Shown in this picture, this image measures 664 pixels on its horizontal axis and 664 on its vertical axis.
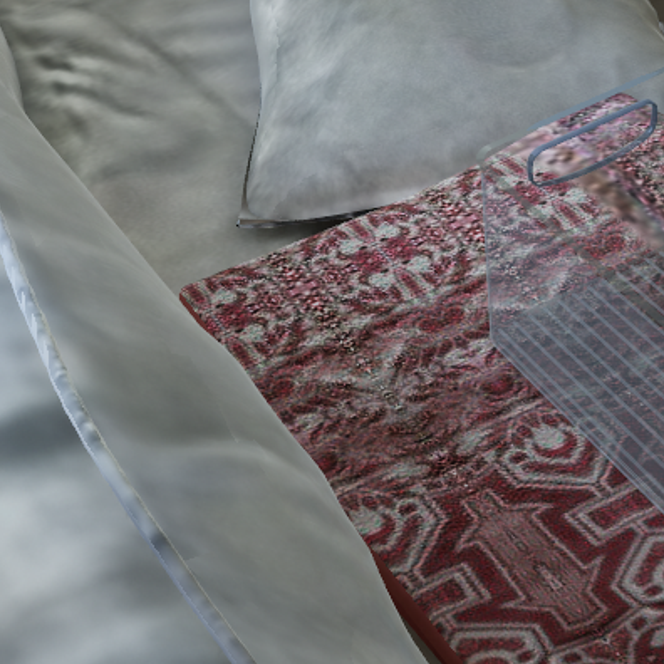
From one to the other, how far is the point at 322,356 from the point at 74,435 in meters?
0.40

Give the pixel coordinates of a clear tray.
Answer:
(587, 302)

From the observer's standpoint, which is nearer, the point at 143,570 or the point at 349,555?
the point at 143,570

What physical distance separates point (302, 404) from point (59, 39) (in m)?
0.74

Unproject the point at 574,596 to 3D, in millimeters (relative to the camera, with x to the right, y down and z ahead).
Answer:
(111, 121, 720)

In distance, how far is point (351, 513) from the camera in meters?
0.77

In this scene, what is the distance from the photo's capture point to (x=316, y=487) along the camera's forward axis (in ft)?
1.65

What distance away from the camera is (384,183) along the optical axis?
1.14 m

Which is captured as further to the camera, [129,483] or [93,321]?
[93,321]

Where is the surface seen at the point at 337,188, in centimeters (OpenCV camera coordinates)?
(0.4, -10.4, 113.8)

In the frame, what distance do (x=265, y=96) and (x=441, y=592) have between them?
1.972ft

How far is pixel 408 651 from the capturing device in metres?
0.46

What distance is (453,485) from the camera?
2.551ft

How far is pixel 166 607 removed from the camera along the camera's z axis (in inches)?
15.21

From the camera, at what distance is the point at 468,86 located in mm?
1142

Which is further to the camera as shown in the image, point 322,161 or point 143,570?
point 322,161

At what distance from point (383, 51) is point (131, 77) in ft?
0.95

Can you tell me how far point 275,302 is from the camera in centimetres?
87.4
